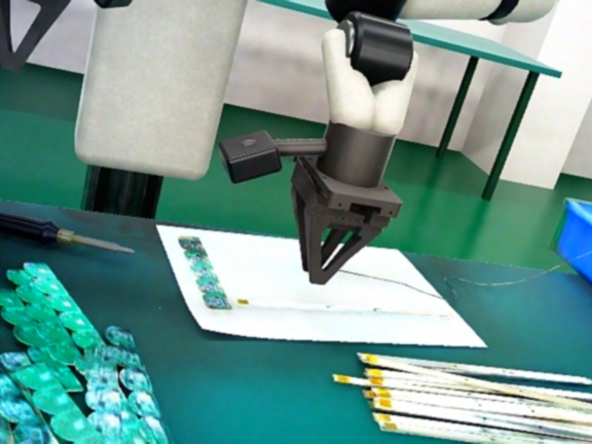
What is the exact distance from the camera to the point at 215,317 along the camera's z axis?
2.063ft

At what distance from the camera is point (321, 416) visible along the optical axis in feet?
1.79

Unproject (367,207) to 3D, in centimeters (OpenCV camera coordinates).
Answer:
(5.9, -1.2, 61.5)

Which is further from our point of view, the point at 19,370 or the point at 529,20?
the point at 529,20

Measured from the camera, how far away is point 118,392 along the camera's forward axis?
50.3 cm

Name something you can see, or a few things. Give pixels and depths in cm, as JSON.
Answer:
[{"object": "white sheet", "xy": [276, 258], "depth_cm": 77.0}, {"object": "white strip", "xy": [459, 378], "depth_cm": 62.9}, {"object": "loose green circuit board", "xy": [126, 411], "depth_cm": 48.9}]

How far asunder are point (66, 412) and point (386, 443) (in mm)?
224

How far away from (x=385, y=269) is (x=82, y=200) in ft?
1.79

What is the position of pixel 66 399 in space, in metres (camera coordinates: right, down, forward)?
(-0.145, 0.112, 0.472)

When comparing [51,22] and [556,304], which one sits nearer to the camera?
[51,22]

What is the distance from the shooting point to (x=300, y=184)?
0.64 m

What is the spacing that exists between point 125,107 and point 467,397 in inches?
21.02

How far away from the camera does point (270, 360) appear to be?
1.960ft

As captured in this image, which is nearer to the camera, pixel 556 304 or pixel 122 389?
pixel 122 389

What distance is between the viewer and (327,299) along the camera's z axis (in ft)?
2.35

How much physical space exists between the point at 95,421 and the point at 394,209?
10.83 inches

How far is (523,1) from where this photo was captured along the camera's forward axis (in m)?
0.72

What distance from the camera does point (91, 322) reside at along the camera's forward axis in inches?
22.85
